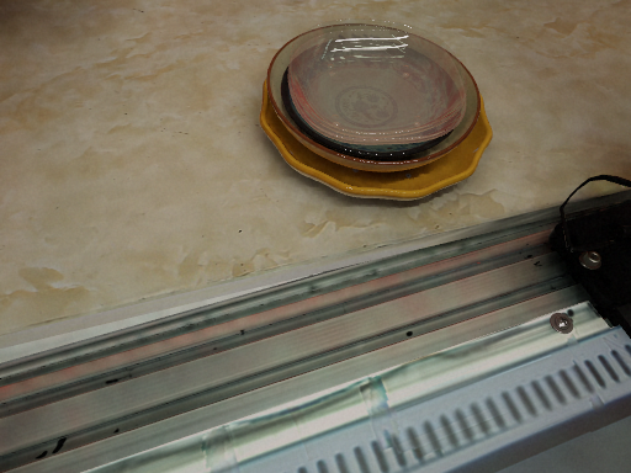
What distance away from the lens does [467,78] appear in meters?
0.43

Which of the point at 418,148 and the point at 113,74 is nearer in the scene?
the point at 418,148

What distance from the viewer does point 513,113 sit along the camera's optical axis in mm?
477

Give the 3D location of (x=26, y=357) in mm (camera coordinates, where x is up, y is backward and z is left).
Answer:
(-78, -327, 186)

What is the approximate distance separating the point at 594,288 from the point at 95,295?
337 millimetres

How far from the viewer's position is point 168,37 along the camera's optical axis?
1.664 ft

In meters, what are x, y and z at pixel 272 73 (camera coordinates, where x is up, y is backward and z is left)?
(0.134, -0.417, 0.035)

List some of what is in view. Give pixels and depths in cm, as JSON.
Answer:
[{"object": "clear plate", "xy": [344, 92], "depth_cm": 41.8}]

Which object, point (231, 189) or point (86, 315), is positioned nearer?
point (86, 315)

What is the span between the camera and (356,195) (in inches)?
14.81

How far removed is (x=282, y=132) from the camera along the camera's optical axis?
0.42 metres

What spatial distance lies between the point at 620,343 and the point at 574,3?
0.45 metres

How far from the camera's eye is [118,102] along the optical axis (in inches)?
17.57

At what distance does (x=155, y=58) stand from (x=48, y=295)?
25.9cm

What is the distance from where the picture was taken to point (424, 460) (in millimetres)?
287

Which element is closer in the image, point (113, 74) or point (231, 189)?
point (231, 189)

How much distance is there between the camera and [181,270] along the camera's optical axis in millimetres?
352

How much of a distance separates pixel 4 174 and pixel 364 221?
0.913ft
